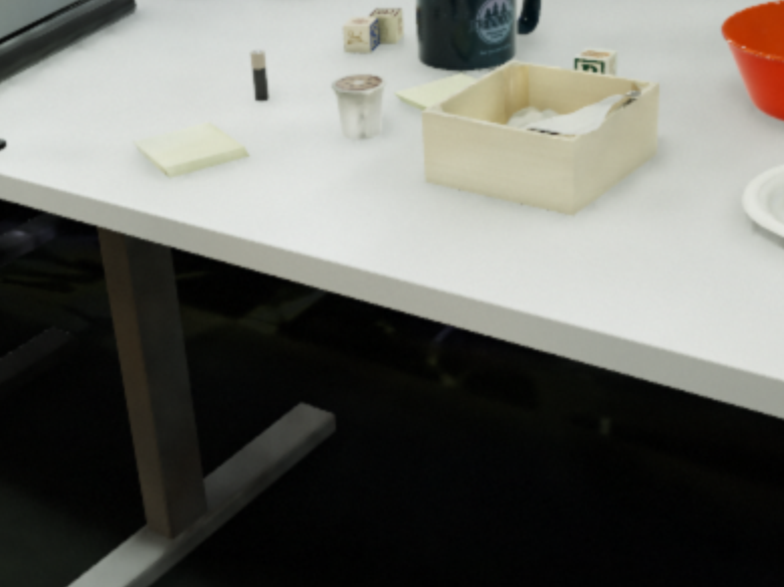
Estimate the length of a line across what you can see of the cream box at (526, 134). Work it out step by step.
Actual size ≈ 18.8 cm
Opposite edges: (422, 119), (654, 154)
Apparent size = √((654 − 422)² + (154 − 119)²) = 235 px
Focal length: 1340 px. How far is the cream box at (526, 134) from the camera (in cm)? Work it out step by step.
Depth = focal length × actual size / apparent size = 1340 × 18.8 / 235 = 107.2 cm
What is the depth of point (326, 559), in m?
1.86
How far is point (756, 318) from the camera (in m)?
0.83
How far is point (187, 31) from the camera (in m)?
1.52
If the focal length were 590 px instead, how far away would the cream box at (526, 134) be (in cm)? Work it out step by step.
Depth = focal length × actual size / apparent size = 590 × 18.8 / 235 = 47.2 cm
